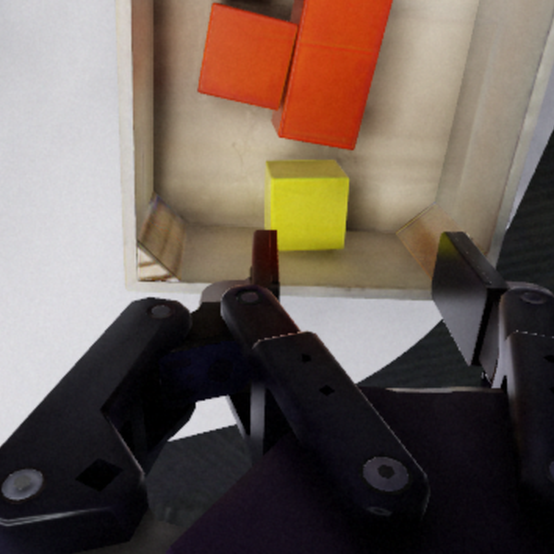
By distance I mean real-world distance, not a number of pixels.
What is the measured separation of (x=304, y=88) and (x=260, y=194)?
56 millimetres

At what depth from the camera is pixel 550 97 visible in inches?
9.73

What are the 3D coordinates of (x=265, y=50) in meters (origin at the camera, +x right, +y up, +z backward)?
(-0.004, 0.076, -0.196)

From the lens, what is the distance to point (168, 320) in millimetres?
115

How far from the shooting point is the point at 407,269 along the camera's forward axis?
225 mm

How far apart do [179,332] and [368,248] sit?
0.466ft

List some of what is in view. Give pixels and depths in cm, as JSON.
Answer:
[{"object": "long red block", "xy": [323, 100], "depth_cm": 20.5}, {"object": "small yellow block", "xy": [313, 202], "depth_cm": 22.1}, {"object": "small red block", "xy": [260, 57], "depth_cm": 19.7}]

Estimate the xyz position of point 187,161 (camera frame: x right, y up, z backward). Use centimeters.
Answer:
(-3.7, 4.7, -23.8)

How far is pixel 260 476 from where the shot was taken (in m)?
0.08

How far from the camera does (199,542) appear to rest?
0.07 m

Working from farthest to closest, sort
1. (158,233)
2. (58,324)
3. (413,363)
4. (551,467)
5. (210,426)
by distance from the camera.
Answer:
(413,363), (210,426), (58,324), (158,233), (551,467)

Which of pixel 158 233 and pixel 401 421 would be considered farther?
pixel 158 233

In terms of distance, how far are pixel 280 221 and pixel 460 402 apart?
13.4cm

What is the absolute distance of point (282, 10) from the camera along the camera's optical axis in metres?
0.22

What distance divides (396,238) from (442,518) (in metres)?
0.19

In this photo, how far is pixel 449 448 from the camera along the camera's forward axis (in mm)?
90

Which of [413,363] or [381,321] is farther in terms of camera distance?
[413,363]

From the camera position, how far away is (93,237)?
25.2 centimetres
